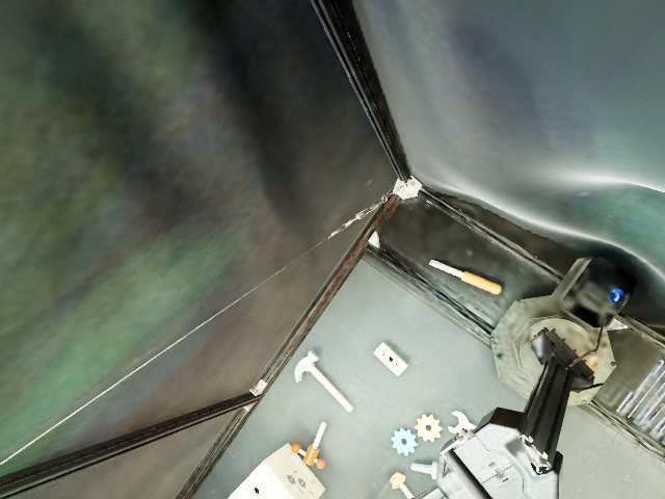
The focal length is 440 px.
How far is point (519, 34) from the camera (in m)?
0.301
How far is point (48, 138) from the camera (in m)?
0.298
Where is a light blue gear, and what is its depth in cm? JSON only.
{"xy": [398, 440], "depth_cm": 91.9}
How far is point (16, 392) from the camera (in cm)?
41.1
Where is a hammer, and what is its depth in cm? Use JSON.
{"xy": [308, 362], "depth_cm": 98.4}
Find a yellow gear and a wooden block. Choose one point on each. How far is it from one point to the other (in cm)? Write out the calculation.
Yellow gear: pixel (435, 421), depth ≈ 90.3 cm
Wooden block: pixel (393, 366), depth ≈ 93.3 cm
Difference in the image plane ≈ 13.5 cm
Depth difference = 93.3 - 90.3 = 3.0 cm
Straight-line distance = √(difference in the image plane² + depth difference²) = √(13.5² + 3.0²) = 13.8 cm
